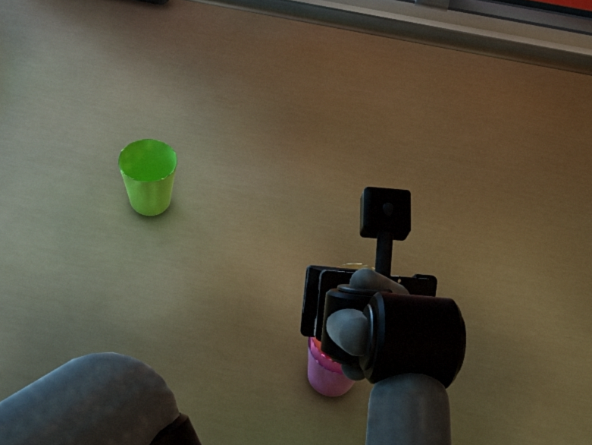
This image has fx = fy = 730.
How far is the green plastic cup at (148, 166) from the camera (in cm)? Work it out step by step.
True size ≈ 10.1 cm
Edge pixels: (140, 139), (163, 211)
Apparent size = √((163 − 140)² + (211 − 139)²) = 76 px
Depth = focal length × true size ÷ apparent size = 730 × 10.1 ÷ 76 = 97.0 cm
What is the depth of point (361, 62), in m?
1.218
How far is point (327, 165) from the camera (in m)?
1.088
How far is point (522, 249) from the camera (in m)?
1.023
